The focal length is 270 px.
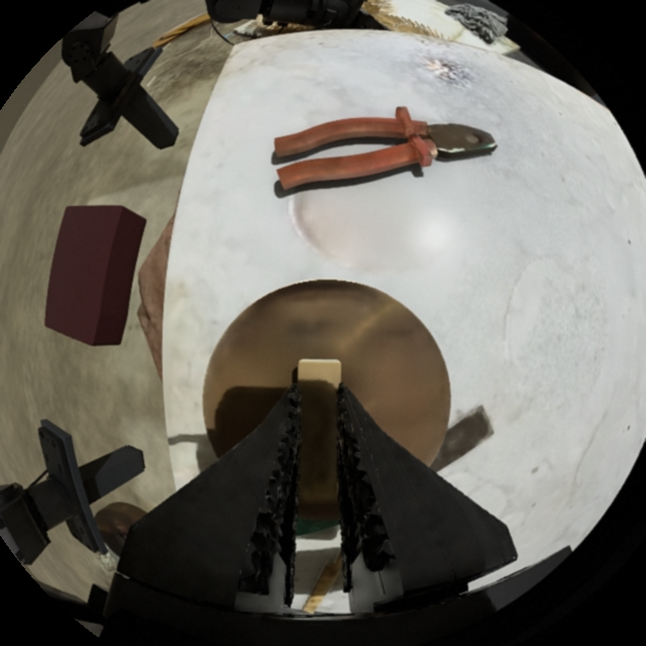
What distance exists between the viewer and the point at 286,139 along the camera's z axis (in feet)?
0.540

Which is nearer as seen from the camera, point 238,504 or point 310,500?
point 238,504

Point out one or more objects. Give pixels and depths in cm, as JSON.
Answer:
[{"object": "red handled pliers", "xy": [435, 137], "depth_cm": 16.0}, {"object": "dark red block", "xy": [87, 313], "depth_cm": 31.3}]

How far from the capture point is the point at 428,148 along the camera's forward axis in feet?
0.509

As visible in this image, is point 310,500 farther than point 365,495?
Yes

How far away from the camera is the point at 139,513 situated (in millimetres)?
352

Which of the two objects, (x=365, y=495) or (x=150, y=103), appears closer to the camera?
(x=365, y=495)

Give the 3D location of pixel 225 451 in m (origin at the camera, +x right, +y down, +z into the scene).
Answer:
(-0.042, 0.055, 0.100)

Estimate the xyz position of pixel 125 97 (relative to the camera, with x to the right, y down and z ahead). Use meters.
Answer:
(-0.290, -0.331, 0.210)

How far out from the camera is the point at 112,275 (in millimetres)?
327

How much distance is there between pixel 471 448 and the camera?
15.7 centimetres

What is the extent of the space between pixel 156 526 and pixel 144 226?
1.644 ft

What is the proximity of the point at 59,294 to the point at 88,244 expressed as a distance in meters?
0.125

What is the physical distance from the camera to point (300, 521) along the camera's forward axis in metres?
0.158

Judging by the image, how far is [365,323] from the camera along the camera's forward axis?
10.6cm

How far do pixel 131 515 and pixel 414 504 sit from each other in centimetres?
61.3

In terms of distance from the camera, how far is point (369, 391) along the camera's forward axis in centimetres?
10.3

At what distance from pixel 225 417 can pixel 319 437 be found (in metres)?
0.042
